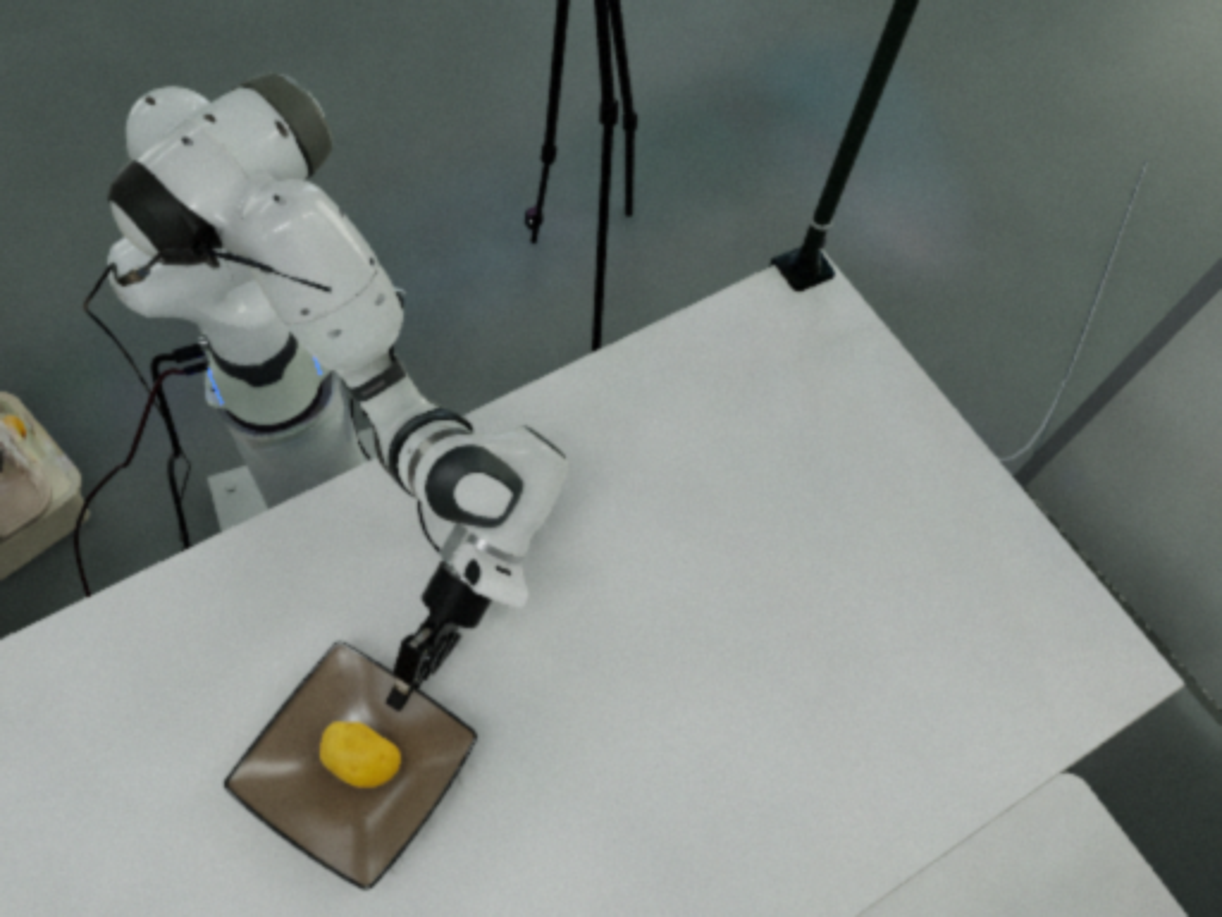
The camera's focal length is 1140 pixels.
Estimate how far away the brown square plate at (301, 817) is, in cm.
132.6
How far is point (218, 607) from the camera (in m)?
1.428
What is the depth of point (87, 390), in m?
2.415
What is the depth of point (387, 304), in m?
1.104
